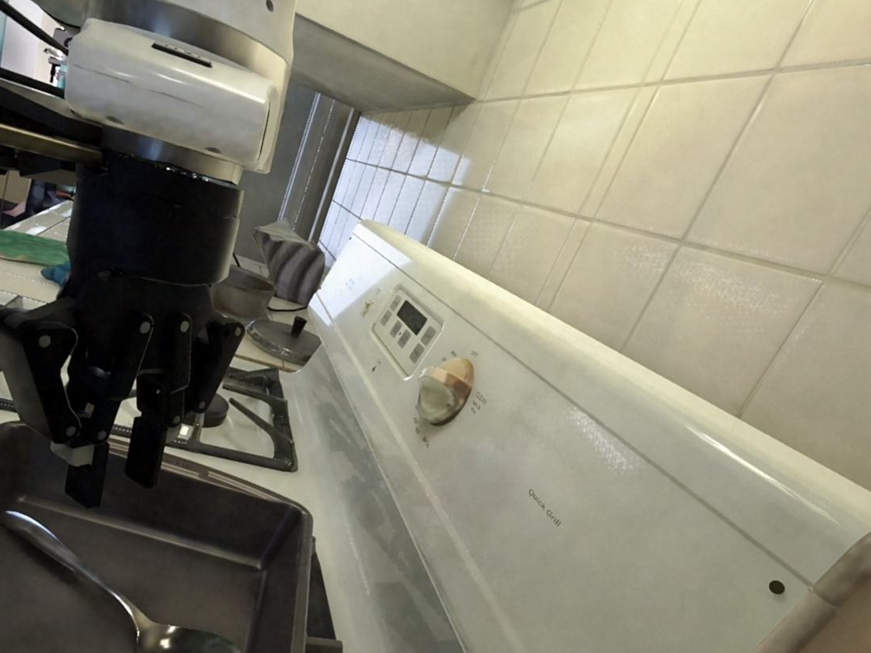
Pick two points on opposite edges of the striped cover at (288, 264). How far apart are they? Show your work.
Physical size ≈ 12.8 cm
Edges: (268, 271), (323, 252)
Size in the image = sqrt((323 - 268)^2 + (271 - 252)^2) = 58 px
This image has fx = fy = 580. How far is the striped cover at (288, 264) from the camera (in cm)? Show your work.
Distance = focal length * physical size / size in the image = 580 * 12.8 / 58 = 128.0 cm
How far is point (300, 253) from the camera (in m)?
1.270
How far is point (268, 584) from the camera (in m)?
0.394
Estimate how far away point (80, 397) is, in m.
0.290
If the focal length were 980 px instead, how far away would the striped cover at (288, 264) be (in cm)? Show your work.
Distance = focal length * physical size / size in the image = 980 * 12.8 / 58 = 216.3 cm
